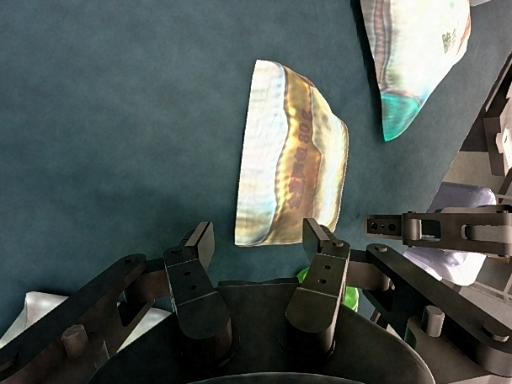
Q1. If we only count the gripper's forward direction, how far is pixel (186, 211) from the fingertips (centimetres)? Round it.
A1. Roughly 2 cm.

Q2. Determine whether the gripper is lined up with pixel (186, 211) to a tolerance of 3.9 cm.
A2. No

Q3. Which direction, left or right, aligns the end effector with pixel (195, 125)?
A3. Left, as far as I can tell.

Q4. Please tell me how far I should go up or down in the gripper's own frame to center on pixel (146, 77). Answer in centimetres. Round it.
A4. Move 10 cm up.

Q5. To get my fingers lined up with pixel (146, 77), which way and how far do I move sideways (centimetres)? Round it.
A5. For pixel (146, 77): 7 cm left.

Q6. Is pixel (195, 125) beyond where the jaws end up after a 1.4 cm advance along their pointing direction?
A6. Yes

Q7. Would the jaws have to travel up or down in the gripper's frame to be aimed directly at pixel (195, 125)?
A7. Move the gripper up.

